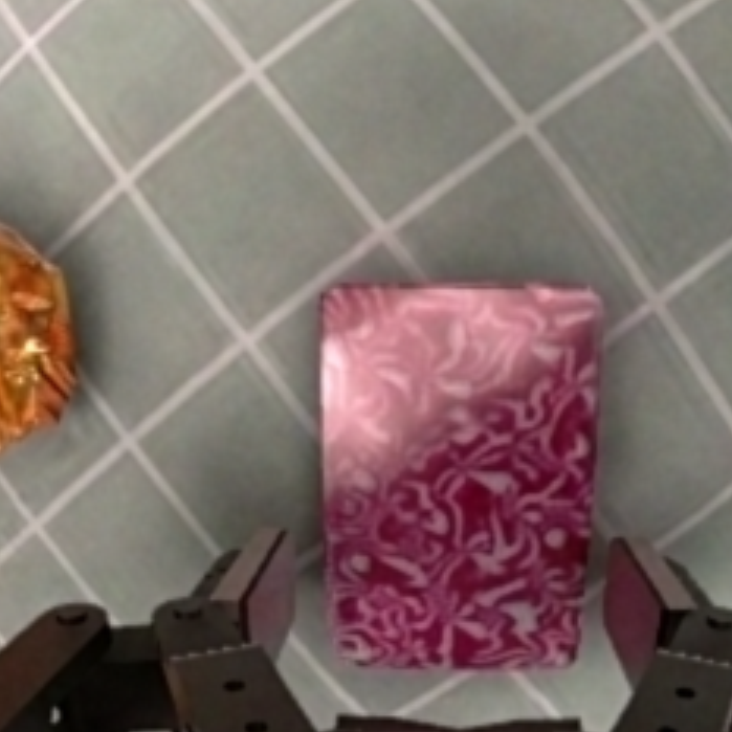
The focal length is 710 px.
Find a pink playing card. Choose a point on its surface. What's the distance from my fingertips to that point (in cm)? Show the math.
Where the fingertips would meet: at (451, 575), depth ≈ 14.9 cm
Pink playing card: at (472, 435), depth ≈ 14.6 cm
Ahead = object depth − fingertip depth = 14.6 − 14.9 = -0.3 cm
Right of the fingertips ≈ 0.4 cm
Down from the fingertips ≈ -3.0 cm
Distance = √(ahead² + right² + down²) = √((-0.3)² + 0.4² + (-3.0)²) = 3.0 cm
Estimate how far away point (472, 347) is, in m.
0.142
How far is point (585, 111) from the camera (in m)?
0.140
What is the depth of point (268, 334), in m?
0.152
